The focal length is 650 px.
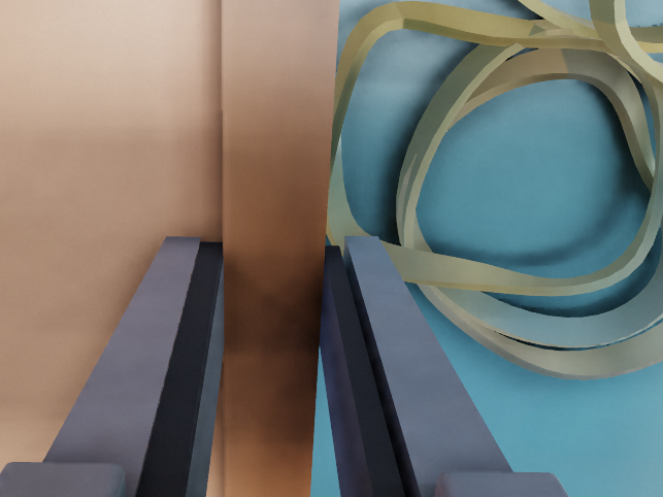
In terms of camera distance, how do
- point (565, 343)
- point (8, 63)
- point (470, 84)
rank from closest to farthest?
1. point (8, 63)
2. point (470, 84)
3. point (565, 343)

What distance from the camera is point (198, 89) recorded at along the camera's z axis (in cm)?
7.1

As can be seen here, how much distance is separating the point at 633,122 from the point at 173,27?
0.358 ft

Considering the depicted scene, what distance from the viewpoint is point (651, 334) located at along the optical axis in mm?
158

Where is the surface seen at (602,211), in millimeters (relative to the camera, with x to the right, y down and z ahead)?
(62, -8, 158)

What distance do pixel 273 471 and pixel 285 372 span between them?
0.052 ft

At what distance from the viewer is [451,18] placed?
0.126 m

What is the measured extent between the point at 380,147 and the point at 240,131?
0.078 meters

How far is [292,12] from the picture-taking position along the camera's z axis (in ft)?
0.214

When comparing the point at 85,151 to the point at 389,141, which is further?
the point at 389,141

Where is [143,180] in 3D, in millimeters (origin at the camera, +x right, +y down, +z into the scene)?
(-22, -8, 75)

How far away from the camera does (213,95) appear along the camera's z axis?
0.072m

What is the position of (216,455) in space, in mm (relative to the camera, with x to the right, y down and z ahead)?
(-16, 29, 91)

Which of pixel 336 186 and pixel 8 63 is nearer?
pixel 8 63

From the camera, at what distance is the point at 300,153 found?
0.071m

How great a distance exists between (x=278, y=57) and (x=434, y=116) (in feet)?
0.240

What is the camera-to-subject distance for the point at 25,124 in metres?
0.071

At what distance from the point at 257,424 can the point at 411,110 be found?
82mm

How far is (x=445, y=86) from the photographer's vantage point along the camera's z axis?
0.135 metres

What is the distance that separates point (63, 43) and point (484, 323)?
115mm

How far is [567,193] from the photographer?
15.5 cm

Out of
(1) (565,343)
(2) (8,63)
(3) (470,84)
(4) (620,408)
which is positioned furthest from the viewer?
(4) (620,408)

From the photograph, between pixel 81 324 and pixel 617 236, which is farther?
pixel 617 236
